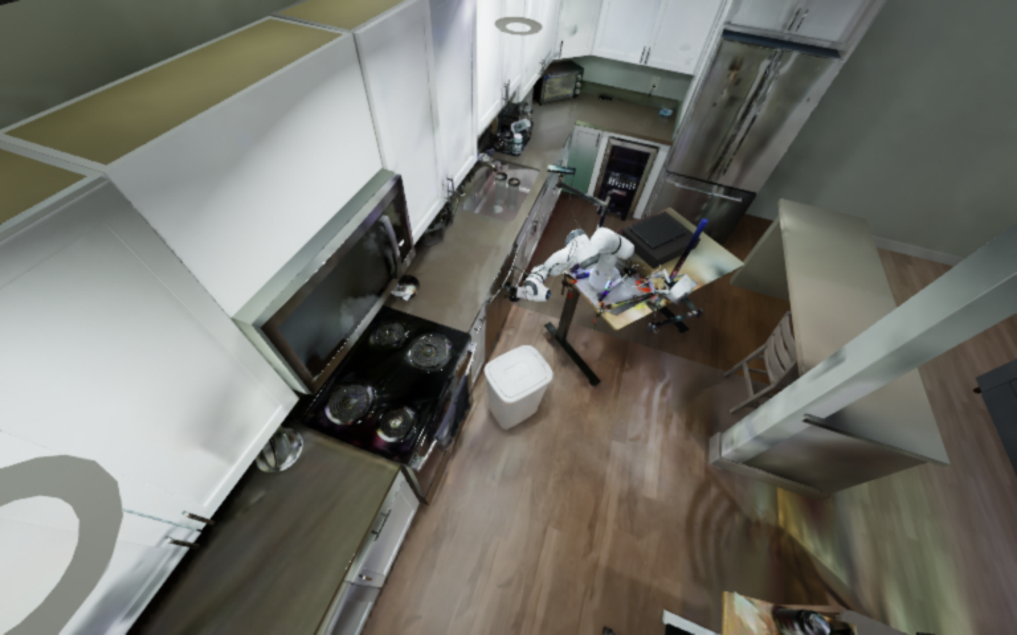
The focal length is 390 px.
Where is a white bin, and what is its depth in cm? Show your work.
Location: (513, 377)
Opposite edges: (491, 387), (545, 360)
Span in the image = sqrt((545 - 491)**2 + (387 - 360)**2) = 60 px
Physical span ~ 39.4 cm
Distance = focal length * physical span / span in the image = 390 * 39.4 / 60 = 256.1 cm
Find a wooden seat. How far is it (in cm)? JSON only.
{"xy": [787, 371], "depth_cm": 244.9}
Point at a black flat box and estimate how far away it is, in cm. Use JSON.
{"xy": [653, 234], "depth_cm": 274.9}
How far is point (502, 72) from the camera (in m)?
2.37
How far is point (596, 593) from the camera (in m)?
2.25
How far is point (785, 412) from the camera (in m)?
2.09
